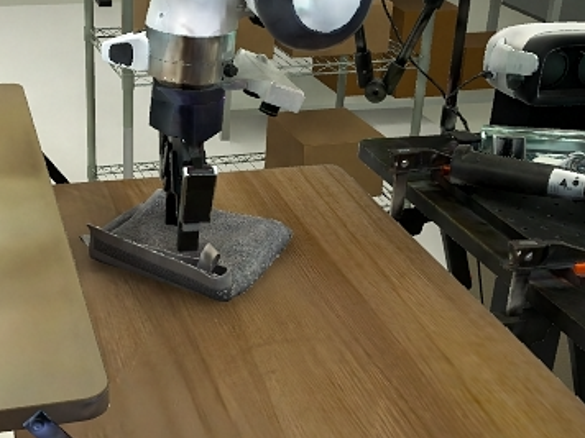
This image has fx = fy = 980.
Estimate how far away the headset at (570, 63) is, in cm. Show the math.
Physical size ≈ 10.6 cm
Endpoints: (570, 22), (570, 104)
Apparent size = 104 - 22 = 82 px
Distance from the camera = focal length × physical size / apparent size = 980 × 10.6 / 82 = 126.7 cm
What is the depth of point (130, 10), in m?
2.174
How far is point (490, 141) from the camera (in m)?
1.221
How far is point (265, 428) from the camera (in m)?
0.755
